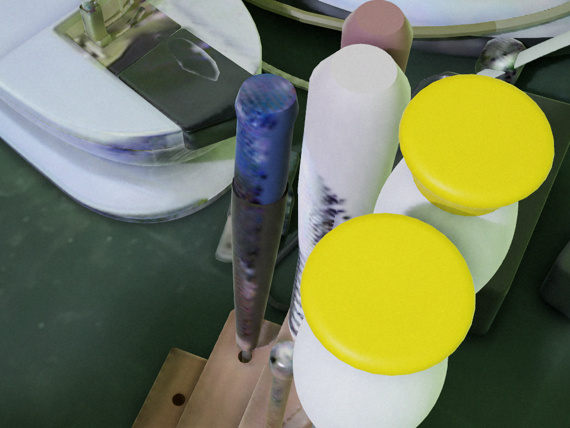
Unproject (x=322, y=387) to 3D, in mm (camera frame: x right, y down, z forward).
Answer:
(3, 16, 79)

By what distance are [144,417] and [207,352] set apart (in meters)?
0.047

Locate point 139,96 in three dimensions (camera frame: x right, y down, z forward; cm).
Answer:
(-4.3, -3.4, 25.0)

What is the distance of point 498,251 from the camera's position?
89 mm

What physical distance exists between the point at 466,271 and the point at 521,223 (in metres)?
0.192

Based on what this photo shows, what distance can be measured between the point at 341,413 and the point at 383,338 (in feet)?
0.049

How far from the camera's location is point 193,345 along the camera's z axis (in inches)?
10.46

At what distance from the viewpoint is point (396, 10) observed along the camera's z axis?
0.127 m

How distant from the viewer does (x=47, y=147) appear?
0.296m

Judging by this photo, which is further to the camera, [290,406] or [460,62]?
[460,62]

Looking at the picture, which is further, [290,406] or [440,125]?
[290,406]

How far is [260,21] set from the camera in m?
0.342

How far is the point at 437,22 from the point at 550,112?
0.055m

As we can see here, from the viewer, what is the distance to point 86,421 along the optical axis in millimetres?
252

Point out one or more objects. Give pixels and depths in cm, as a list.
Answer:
- beige cable (419,30): 29.5 cm
- white dark grey screwdriver (397,326): 6.9 cm

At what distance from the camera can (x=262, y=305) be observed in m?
0.183

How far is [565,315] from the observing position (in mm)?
273

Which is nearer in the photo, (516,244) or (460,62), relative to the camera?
(516,244)
